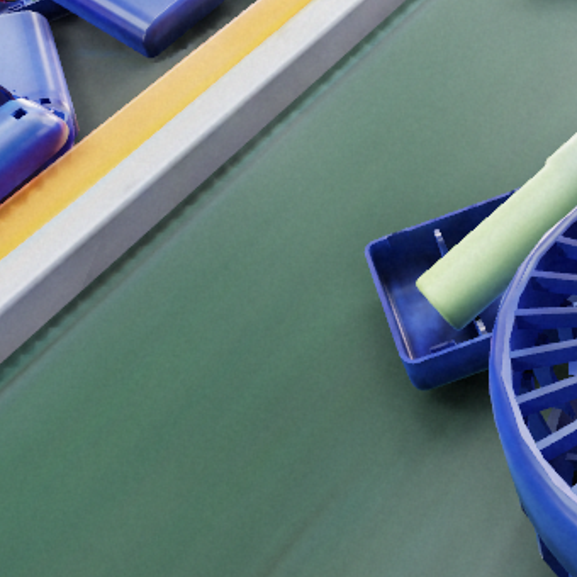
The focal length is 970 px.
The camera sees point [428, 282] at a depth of 19.5 cm.
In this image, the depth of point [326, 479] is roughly 18.9 cm.
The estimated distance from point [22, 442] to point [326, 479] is 7.5 cm.
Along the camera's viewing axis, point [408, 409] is 19.5 cm out.
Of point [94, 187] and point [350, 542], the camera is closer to point [350, 542].
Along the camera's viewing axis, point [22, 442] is 22.4 cm out.
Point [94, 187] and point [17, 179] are 2.3 cm apart.
